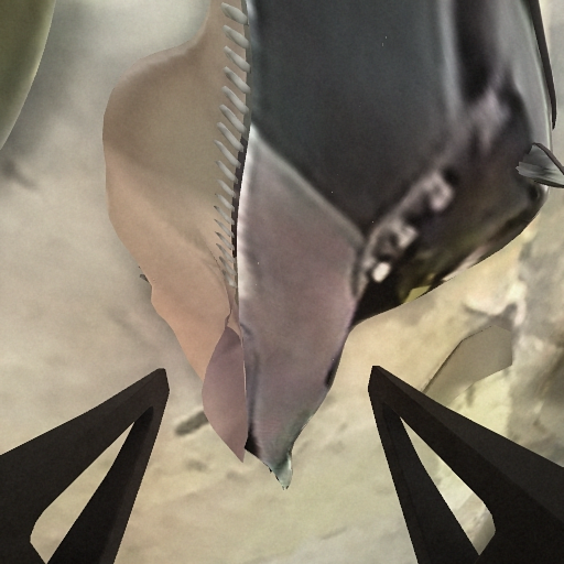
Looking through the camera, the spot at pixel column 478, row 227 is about 13 centimetres away.
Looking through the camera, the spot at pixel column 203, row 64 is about 8 centimetres away.
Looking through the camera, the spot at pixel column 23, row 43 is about 7 centimetres away.
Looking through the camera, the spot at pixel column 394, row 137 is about 9 centimetres away.
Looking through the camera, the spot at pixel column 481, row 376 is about 17 centimetres away.
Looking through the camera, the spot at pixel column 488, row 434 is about 6 centimetres away.
